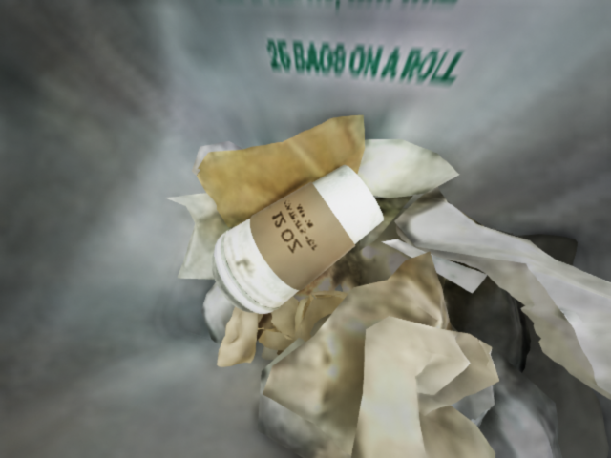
Distance (the spot at (60, 362), the spot at (508, 353)) (centimeters) ... 34.5
depth at the spot at (288, 350) (centimeters) ... 14.4
distance camera to the spot at (445, 214) (centimeters) ... 14.6
